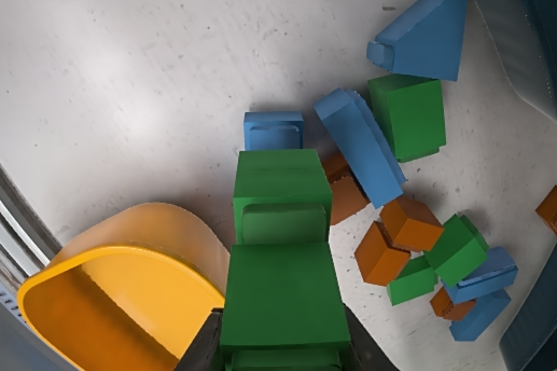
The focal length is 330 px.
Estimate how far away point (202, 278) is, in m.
0.158
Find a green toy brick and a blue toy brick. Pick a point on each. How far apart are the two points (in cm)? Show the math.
Green toy brick: at (301, 200), depth ≈ 10.4 cm
Blue toy brick: at (349, 127), depth ≈ 16.0 cm
Difference in the image plane ≈ 4.4 cm
Depth difference = 16.0 - 10.4 = 5.6 cm
Straight-line distance = √(difference in the image plane² + depth difference²) = √(4.4² + 5.6²) = 7.1 cm
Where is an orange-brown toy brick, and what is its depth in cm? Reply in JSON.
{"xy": [385, 269], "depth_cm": 20.5}
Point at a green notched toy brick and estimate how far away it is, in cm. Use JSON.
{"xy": [303, 329], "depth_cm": 7.5}
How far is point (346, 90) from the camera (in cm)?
18.3
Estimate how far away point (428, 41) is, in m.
0.140
